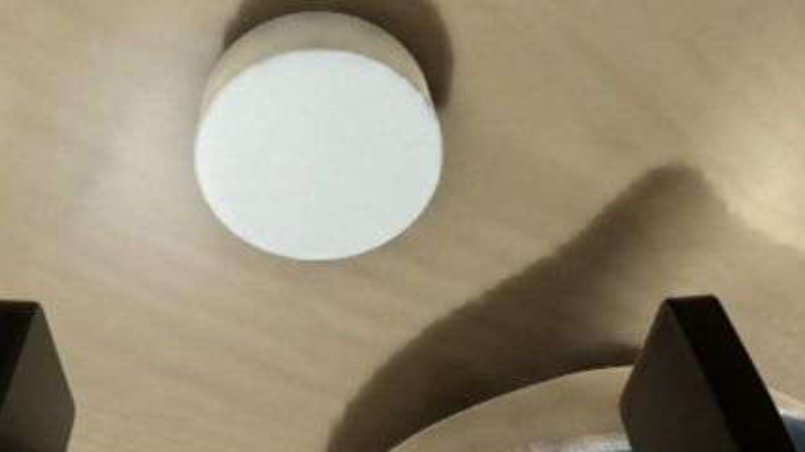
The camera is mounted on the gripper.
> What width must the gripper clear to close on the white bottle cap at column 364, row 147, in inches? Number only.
1.7
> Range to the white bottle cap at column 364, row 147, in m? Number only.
0.123
